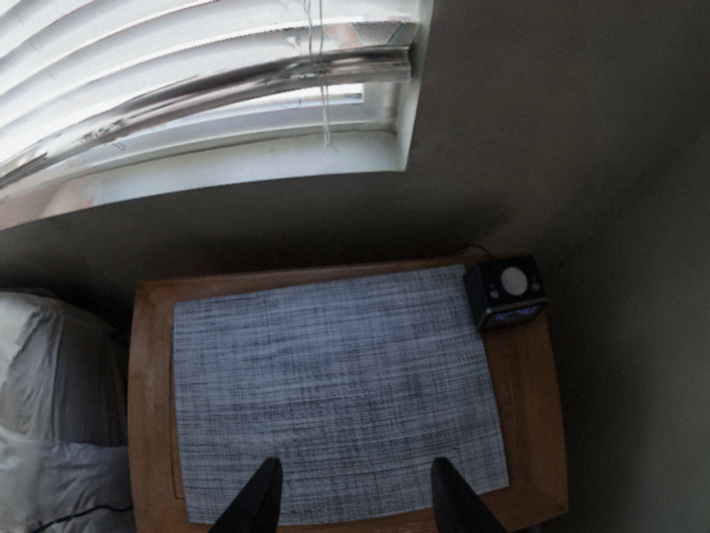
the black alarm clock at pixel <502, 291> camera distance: 16.1 inches.
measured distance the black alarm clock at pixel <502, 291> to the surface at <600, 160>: 10.1 inches.
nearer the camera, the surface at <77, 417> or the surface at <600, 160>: The surface at <600, 160>.
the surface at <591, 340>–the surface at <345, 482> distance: 24.8 inches.
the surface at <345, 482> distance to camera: 14.8 inches.
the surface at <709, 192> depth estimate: 12.1 inches.
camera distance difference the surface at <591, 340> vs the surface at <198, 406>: 9.3 inches.
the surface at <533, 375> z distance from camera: 16.8 inches.
